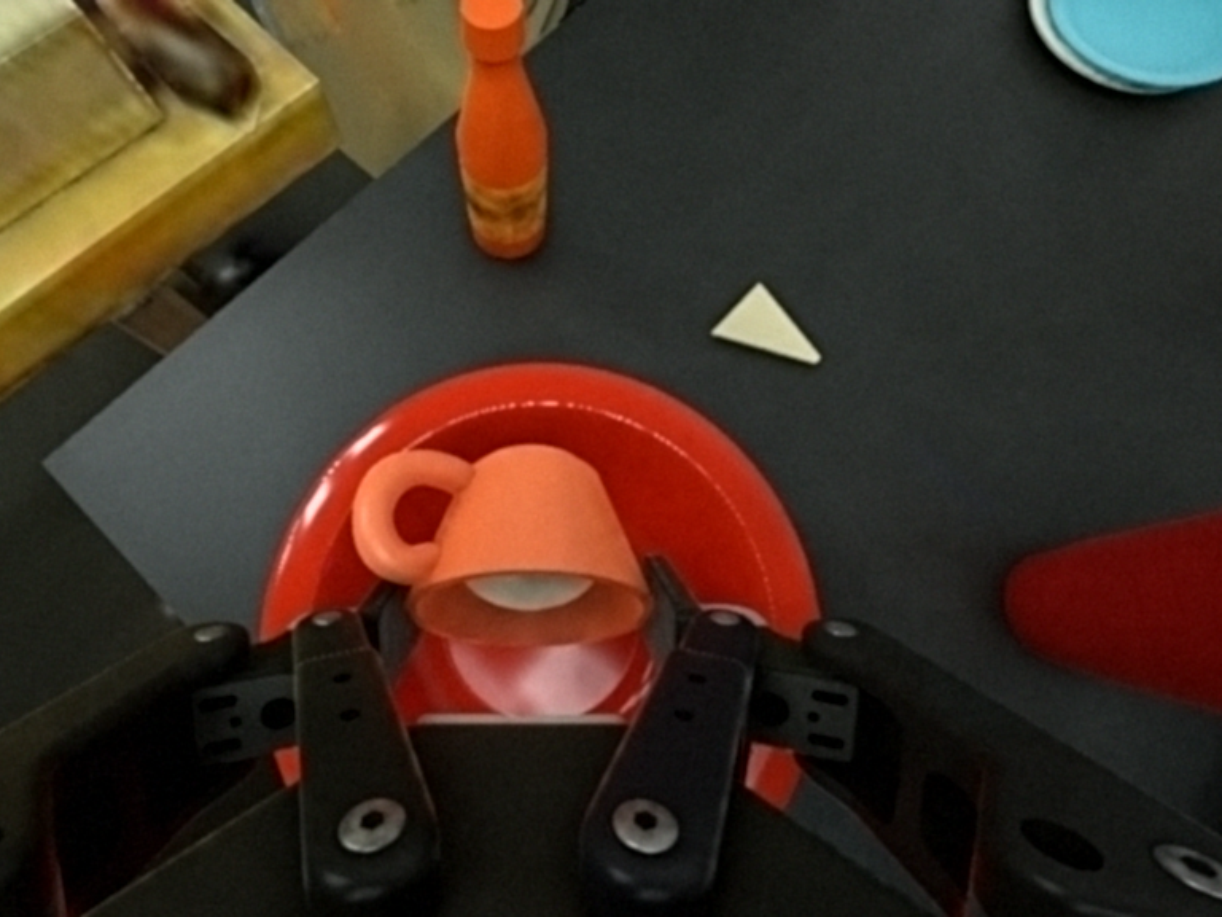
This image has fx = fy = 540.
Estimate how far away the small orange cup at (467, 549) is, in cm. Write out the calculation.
Real size ≈ 6.0 cm
Edge pixels: (361, 554), (626, 542)
Size in pixels = √((626 − 361)² + (554 − 542)²) = 265 px
Depth = focal length × real size / size in pixels = 540 × 6.0 / 265 = 12.2 cm
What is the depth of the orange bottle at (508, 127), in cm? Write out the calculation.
Real size ≈ 3.3 cm
Edge pixels: (456, 130), (545, 125)
Size in pixels = √((545 − 456)² + (130 − 125)²) = 89 px
Depth = focal length × real size / size in pixels = 540 × 3.3 / 89 = 20.0 cm
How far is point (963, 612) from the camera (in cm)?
22.2
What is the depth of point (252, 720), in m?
0.093
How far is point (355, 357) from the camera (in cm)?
24.5
